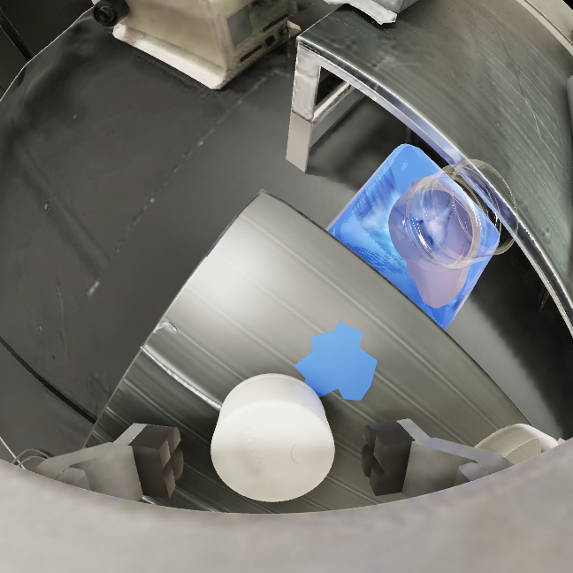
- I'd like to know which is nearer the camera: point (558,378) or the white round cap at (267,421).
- The white round cap at (267,421)
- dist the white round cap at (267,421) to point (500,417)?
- 120 millimeters
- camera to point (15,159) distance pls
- 241 millimeters
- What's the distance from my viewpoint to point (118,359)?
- 249 millimeters
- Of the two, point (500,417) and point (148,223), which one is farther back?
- Point (148,223)
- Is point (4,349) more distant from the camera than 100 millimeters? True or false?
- True
